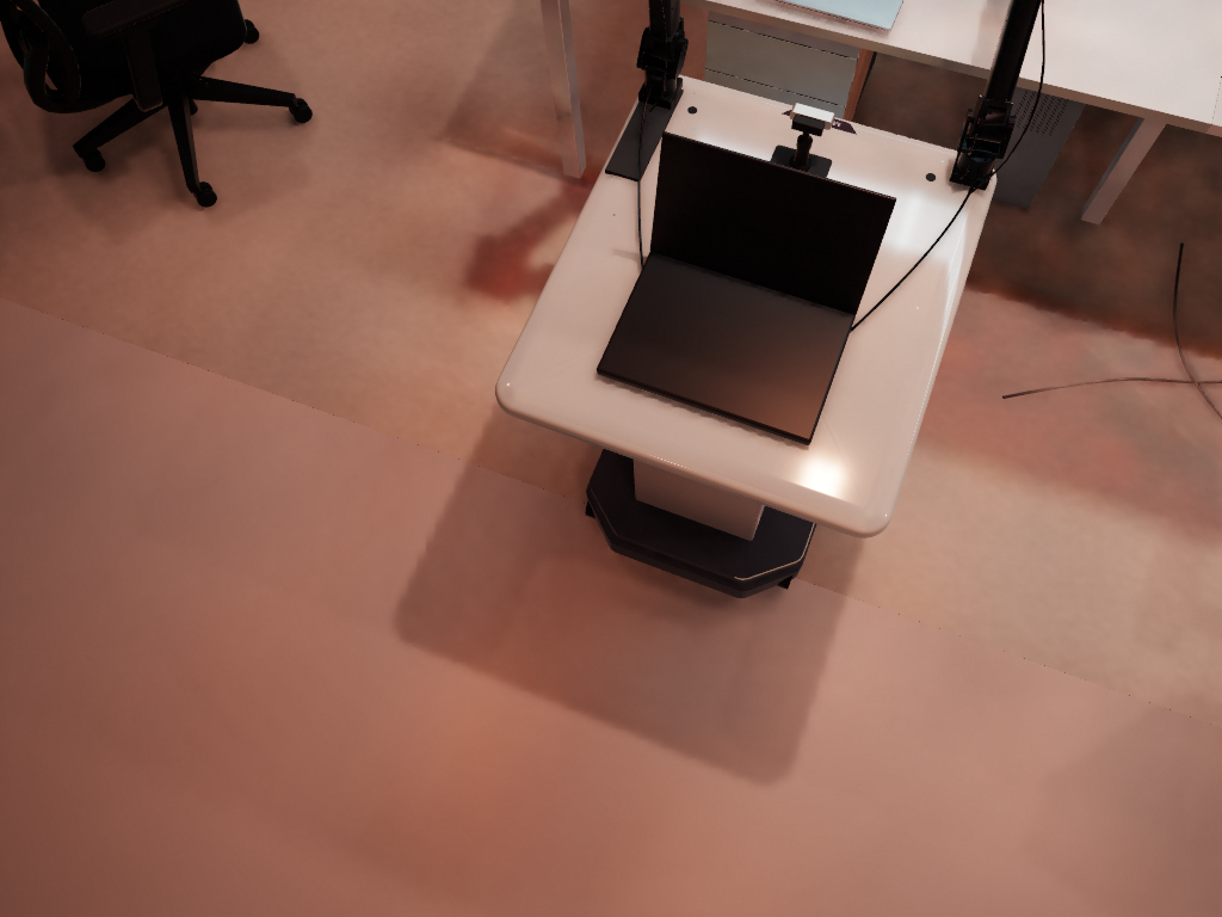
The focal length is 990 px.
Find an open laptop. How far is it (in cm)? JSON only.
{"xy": [724, 331], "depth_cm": 170.6}
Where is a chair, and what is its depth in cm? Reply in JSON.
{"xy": [150, 45], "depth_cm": 238.5}
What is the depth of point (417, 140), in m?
2.88
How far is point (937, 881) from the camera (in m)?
2.05
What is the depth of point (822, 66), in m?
2.32
